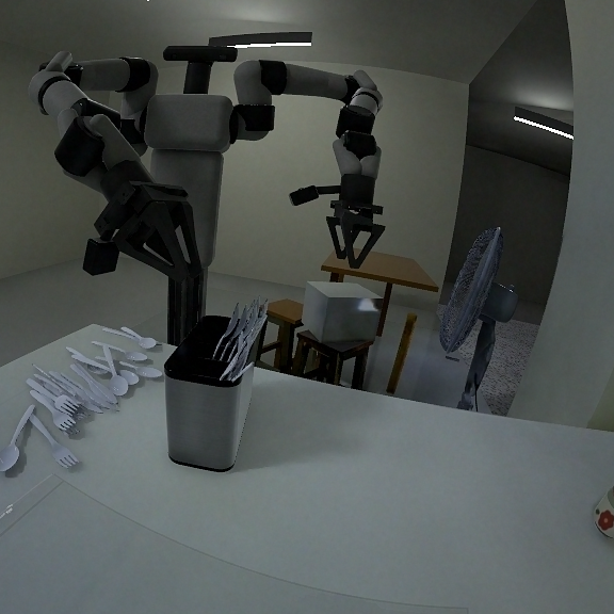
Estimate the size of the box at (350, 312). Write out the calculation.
Actual span ≈ 37.9 cm
Edges: (302, 311), (380, 314)
Apparent span = √((380 - 302)² + (314 - 311)²) = 78 px
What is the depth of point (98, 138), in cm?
31.0
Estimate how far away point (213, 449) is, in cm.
36.6
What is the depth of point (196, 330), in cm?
46.8
